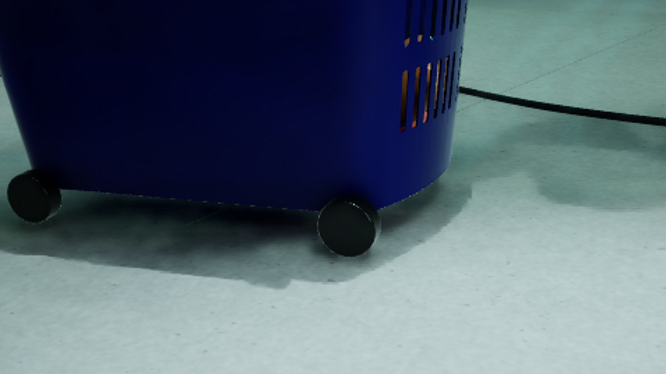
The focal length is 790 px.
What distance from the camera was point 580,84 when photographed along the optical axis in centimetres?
102.4

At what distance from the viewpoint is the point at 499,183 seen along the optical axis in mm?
698

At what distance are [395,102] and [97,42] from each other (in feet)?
0.745

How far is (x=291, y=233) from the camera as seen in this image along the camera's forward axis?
0.618 meters

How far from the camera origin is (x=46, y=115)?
2.083ft

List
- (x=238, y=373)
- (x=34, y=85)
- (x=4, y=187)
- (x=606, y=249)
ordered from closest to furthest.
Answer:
(x=238, y=373) < (x=606, y=249) < (x=34, y=85) < (x=4, y=187)

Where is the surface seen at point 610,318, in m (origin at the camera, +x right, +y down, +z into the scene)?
(0.165, 0.078, 0.472)

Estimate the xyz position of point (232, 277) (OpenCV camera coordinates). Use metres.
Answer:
(-0.070, 0.063, 0.552)

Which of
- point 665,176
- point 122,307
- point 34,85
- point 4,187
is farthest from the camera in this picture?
point 4,187

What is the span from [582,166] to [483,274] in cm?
24.2

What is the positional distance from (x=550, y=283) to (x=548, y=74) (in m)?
0.629

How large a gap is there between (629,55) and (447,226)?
0.703 meters

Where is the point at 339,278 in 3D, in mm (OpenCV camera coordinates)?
(5, 62, 541)

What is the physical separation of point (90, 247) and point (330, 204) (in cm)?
19.7

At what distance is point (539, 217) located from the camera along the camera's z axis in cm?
62.2

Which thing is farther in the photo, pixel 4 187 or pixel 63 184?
pixel 4 187

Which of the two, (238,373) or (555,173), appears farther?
(555,173)

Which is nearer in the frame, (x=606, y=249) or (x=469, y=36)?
(x=606, y=249)

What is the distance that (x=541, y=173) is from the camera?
2.347ft

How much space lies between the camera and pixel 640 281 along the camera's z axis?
1.686 feet

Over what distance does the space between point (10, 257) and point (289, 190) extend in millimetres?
221

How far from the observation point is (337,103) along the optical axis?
21.32 inches

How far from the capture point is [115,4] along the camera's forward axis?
0.570 meters
